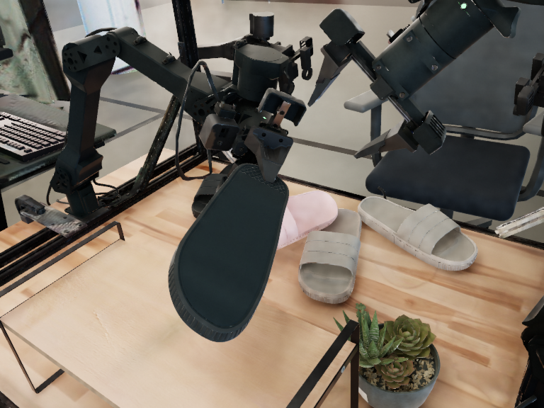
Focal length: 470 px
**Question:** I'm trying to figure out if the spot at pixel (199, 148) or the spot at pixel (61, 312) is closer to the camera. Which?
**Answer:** spot at pixel (61, 312)

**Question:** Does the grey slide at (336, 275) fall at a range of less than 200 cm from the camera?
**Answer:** Yes.

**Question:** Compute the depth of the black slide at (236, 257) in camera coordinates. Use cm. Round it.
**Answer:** 46

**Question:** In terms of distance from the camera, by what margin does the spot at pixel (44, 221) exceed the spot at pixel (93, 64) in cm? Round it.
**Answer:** 26

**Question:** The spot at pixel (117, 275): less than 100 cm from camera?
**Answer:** Yes.

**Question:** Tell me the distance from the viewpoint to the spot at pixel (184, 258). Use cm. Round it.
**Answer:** 44

